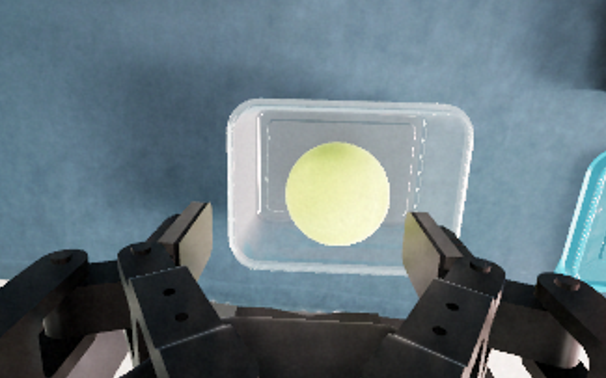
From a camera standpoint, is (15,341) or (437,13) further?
(437,13)

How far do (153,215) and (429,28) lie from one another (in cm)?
23.6

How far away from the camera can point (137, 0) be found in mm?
241

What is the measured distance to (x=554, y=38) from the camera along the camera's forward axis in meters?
0.249

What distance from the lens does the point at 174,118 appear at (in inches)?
10.52

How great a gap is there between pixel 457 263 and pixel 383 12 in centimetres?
19.3

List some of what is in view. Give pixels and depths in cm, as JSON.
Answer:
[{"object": "bright yellow ball", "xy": [319, 192], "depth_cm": 21.8}]

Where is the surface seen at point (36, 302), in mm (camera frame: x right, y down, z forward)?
(-56, 24, 82)

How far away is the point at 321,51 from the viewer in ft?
0.826

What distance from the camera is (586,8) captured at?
24.3 centimetres

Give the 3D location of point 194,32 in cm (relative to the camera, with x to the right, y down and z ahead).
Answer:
(-7.2, -10.5, 24.8)

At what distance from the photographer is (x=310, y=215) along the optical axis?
22.3 centimetres

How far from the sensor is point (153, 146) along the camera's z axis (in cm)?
27.4

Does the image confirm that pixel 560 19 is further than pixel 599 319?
Yes

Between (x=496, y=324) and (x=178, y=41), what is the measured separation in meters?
0.239

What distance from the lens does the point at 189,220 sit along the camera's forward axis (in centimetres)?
12.7

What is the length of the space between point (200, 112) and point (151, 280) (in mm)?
201

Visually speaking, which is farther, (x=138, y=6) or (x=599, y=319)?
(x=138, y=6)
